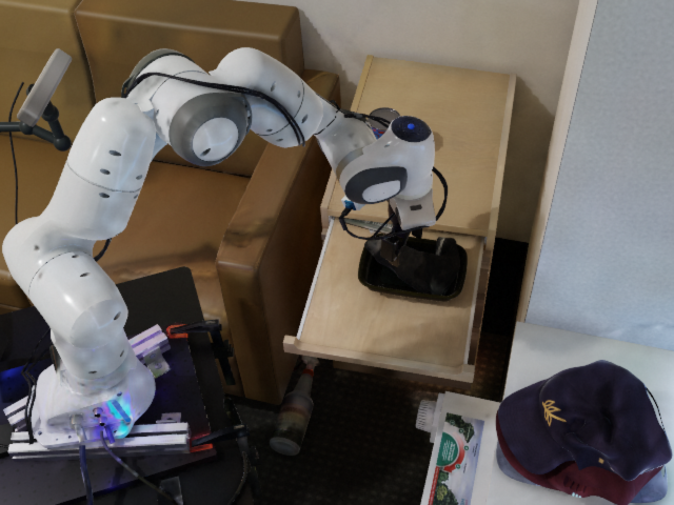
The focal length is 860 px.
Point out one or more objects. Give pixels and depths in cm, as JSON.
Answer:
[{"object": "dark blue cap", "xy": [543, 415], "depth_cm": 142.7}, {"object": "spray bottle", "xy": [292, 415], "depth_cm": 233.6}]

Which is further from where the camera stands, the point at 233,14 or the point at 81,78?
the point at 81,78

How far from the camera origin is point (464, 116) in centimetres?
210.3

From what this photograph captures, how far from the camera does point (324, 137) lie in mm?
1530

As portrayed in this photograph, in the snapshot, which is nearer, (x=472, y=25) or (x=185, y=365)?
(x=185, y=365)

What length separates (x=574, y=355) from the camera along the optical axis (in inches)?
63.48

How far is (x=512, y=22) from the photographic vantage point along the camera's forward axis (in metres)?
2.08

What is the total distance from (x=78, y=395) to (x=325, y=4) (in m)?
1.21

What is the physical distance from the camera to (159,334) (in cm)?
166.3

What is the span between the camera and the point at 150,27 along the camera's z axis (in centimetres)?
220.0

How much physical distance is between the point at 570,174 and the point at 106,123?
2.302 feet

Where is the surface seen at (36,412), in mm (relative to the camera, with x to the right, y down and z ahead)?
(-535, 286, 1529)

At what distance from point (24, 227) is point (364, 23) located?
1.18 metres

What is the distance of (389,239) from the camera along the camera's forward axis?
163.9cm

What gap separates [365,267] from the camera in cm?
182.3

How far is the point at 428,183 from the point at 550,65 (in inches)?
30.51

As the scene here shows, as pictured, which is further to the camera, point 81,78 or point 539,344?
point 81,78

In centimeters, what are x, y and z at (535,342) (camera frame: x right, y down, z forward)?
(37.7, 17.1, 163.4)
